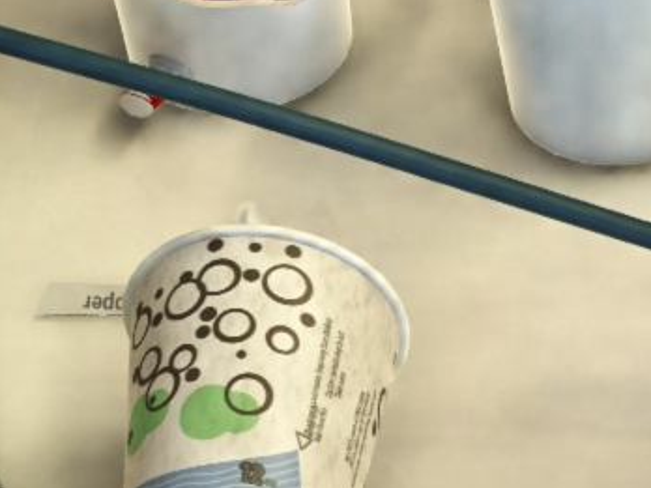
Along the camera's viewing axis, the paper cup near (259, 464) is 1.30 m out.
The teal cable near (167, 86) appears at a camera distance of 1.35 m.
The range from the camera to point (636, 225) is 1.37 m.
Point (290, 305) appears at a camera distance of 1.33 m.
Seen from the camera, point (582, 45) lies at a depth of 1.45 m.
